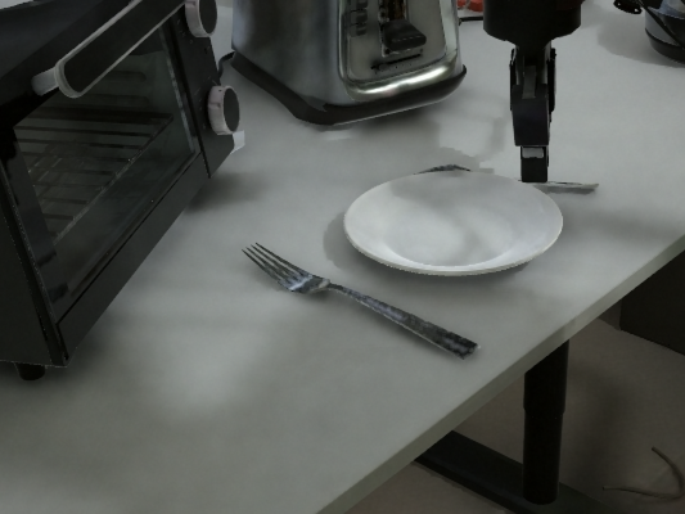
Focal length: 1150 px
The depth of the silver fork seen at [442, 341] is 78.3 centimeters.
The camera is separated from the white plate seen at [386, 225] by 93.4 centimeters.
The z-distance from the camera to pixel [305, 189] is 100.9 centimeters.
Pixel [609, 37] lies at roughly 131.6 centimeters from the camera.
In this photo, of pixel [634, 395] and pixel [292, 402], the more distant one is pixel [634, 395].
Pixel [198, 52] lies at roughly 97.1 centimeters from the camera.
